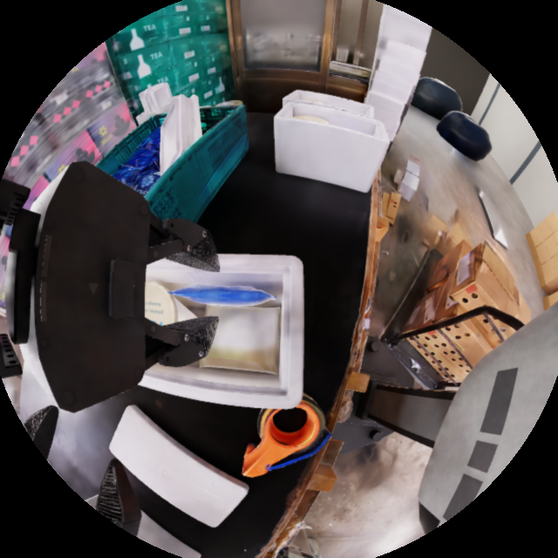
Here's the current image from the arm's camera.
Compare the depth of the white foam lids at [158, 96] and the white foam box at [347, 156]; which is closer to the camera? the white foam box
Compare the depth of pixel [265, 329] and pixel [306, 264]. Which is farther? pixel [306, 264]
Which has the larger distance to the camera, pixel [210, 73] or the ice pack at [229, 293]? pixel [210, 73]
